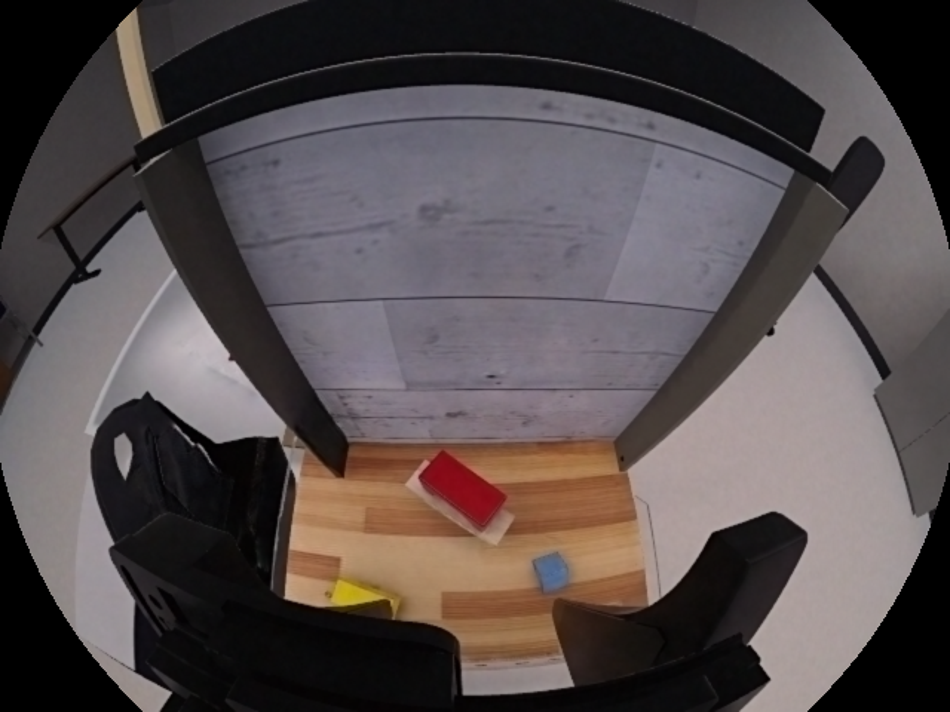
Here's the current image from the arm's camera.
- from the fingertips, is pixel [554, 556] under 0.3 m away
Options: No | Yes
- Yes
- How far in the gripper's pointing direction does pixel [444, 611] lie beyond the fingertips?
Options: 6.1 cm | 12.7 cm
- 12.7 cm
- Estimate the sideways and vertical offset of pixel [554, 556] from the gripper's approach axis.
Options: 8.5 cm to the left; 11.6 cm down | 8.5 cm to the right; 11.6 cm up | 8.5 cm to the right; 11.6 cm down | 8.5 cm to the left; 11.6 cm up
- 8.5 cm to the right; 11.6 cm down
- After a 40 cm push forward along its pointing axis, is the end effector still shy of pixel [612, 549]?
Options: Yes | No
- No
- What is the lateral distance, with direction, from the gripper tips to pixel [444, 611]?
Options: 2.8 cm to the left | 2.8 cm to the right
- 2.8 cm to the left
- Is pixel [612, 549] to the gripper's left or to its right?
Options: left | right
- right
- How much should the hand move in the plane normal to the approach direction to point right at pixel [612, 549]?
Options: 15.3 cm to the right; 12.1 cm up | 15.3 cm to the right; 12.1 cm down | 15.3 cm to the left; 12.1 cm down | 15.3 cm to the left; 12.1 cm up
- 15.3 cm to the right; 12.1 cm down
